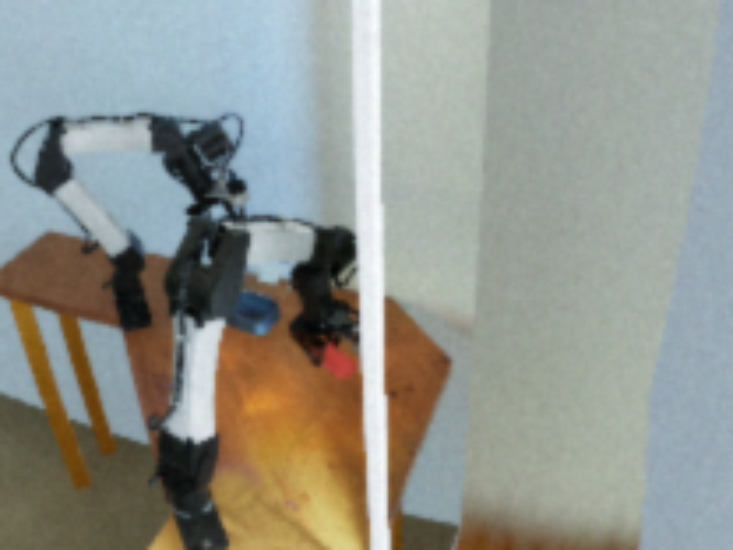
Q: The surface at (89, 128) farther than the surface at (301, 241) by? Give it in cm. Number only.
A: 23
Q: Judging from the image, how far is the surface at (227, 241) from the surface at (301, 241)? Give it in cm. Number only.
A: 18
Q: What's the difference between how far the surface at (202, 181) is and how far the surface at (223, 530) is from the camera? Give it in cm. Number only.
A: 37
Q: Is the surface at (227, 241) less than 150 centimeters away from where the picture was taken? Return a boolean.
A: True
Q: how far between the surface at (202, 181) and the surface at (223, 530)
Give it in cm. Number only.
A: 70
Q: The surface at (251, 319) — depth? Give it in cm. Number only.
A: 161
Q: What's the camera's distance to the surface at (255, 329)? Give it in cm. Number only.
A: 157
